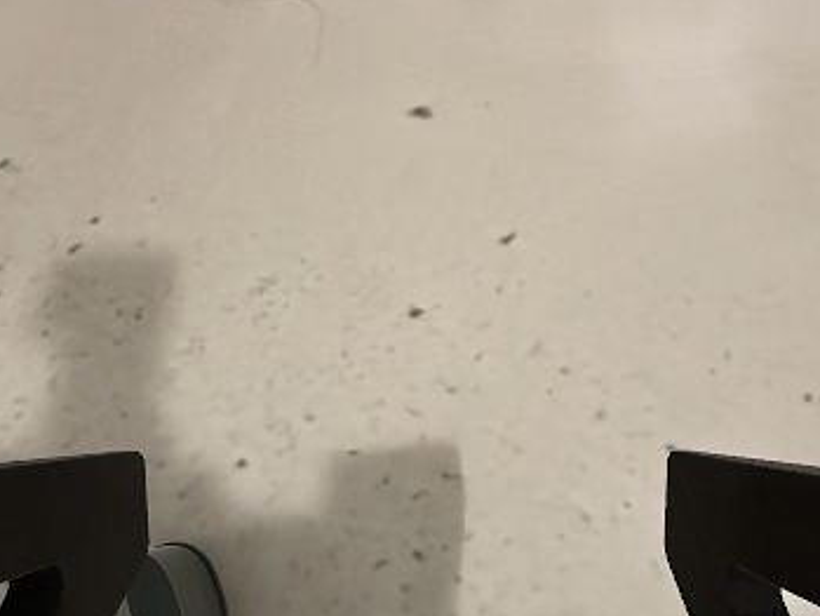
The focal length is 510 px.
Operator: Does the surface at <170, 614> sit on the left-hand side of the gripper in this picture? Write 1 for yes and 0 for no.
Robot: 1
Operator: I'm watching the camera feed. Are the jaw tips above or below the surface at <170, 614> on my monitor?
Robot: above
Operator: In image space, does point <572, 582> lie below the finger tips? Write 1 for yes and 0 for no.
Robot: 1
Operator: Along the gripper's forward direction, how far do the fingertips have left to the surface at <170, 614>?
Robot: 3.5 cm
